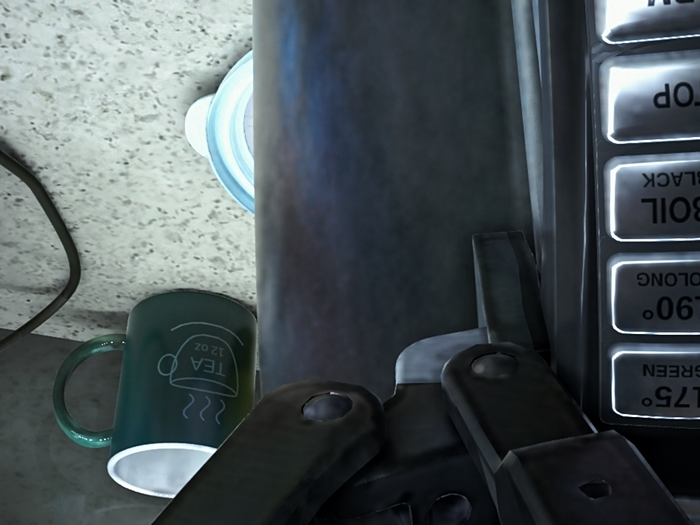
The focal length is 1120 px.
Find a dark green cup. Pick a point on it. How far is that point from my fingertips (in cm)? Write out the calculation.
Where the fingertips would meet: at (648, 278), depth: about 17.2 cm
Dark green cup: at (152, 453), depth: about 72.6 cm
Forward = object depth - fingertip depth = 72.6 - 17.2 = 55.4 cm
Right of the fingertips: about -23.1 cm
Down from the fingertips: about 12.1 cm
Straight-line distance = sqrt(forward^2 + right^2 + down^2) = sqrt(55.4^2 + (-23.1)^2 + 12.1^2) = 61.2 cm
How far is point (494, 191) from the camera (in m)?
0.182
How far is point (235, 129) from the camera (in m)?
0.573
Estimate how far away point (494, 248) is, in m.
0.159
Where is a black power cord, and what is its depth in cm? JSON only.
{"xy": [4, 157], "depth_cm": 57.9}
